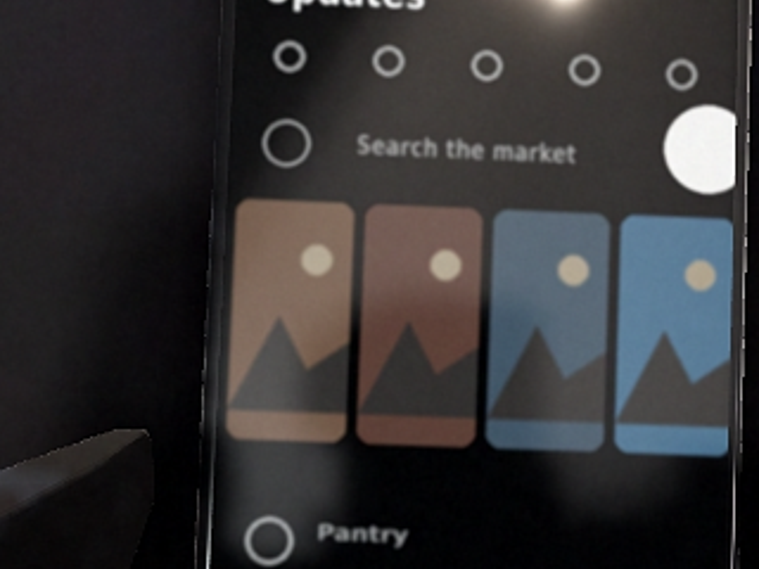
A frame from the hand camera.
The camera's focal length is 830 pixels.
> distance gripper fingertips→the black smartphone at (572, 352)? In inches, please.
~0.9 inches
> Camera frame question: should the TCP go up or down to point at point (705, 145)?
up
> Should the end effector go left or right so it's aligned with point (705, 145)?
right
